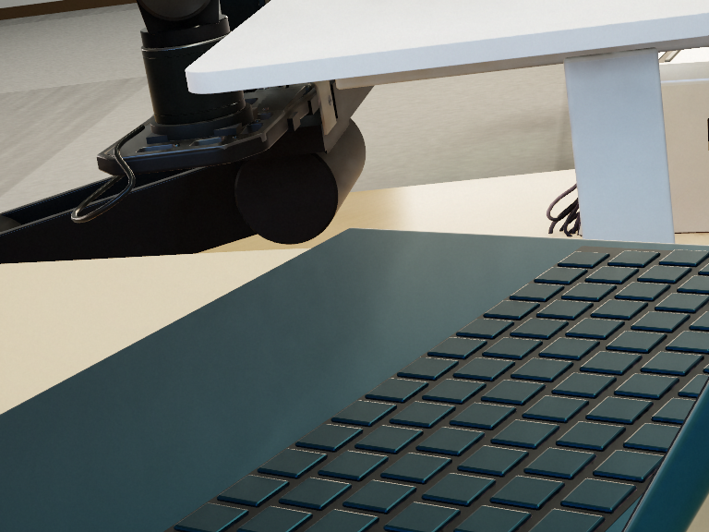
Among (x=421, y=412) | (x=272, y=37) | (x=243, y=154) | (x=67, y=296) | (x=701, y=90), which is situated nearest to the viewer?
(x=421, y=412)

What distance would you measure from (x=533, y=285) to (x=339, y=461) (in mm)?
149

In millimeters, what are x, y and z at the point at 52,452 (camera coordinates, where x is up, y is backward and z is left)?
(-57, -497, 93)

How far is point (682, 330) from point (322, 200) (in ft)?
3.803

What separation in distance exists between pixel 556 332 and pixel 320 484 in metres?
0.123

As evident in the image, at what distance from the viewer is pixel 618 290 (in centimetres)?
56.4

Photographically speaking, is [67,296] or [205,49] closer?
[67,296]

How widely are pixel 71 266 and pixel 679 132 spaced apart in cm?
240.3

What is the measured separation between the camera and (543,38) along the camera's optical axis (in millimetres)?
1094

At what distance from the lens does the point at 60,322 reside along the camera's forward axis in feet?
2.305

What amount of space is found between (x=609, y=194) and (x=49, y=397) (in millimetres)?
755

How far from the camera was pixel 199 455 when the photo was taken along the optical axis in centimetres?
47.7

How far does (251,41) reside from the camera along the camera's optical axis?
124.5 centimetres

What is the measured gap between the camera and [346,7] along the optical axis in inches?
52.96

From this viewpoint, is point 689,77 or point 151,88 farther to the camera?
point 689,77

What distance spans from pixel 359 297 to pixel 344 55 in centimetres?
54.3

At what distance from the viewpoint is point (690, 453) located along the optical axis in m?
0.202

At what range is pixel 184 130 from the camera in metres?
1.370

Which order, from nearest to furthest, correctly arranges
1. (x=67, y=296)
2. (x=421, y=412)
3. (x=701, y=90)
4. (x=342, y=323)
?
1. (x=421, y=412)
2. (x=342, y=323)
3. (x=67, y=296)
4. (x=701, y=90)

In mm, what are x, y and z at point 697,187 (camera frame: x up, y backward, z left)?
(151, -3076, -655)

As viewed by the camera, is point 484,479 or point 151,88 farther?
point 151,88

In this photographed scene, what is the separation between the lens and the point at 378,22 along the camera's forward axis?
48.84 inches

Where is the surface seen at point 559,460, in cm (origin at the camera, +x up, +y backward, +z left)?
(-5.2, -43.4, -5.5)
